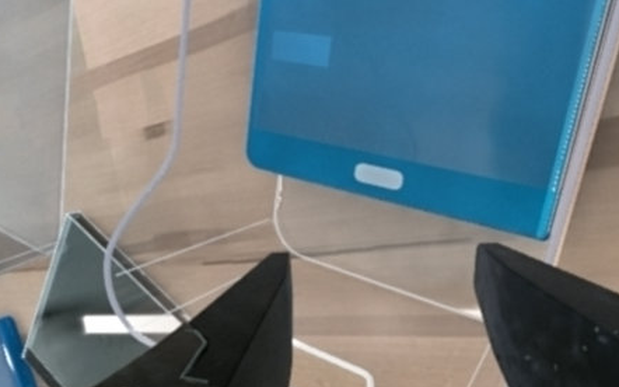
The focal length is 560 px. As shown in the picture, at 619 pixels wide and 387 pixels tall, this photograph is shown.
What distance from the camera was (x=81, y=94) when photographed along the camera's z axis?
375 mm

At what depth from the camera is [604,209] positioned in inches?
8.80

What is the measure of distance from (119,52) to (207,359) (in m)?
0.33

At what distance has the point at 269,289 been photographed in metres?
0.09

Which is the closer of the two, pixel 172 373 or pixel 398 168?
pixel 172 373

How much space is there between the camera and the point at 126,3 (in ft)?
1.13

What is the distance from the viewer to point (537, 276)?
85 mm

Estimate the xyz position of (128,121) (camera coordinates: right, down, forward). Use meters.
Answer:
(-0.114, -0.045, 0.356)

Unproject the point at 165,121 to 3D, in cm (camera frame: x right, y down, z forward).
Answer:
(-8.6, -4.3, 34.0)

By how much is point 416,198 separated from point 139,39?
20.7cm

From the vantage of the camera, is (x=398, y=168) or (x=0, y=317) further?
(x=0, y=317)

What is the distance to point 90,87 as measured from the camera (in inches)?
14.57

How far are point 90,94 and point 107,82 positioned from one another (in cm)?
1.9

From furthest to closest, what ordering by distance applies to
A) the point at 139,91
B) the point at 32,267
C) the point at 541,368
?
the point at 32,267 → the point at 139,91 → the point at 541,368

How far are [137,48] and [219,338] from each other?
0.31 m

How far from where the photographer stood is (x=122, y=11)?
0.35 m

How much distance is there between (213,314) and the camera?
7.6cm

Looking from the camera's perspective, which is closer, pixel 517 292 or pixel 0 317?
pixel 517 292

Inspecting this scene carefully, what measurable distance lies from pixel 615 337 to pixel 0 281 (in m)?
0.49

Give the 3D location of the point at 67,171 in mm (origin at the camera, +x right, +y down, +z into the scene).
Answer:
(-168, -15, 394)

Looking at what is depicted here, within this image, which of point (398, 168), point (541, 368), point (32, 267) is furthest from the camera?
point (32, 267)

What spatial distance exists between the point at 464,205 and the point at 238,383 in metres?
0.17

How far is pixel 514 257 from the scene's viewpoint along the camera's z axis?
95mm
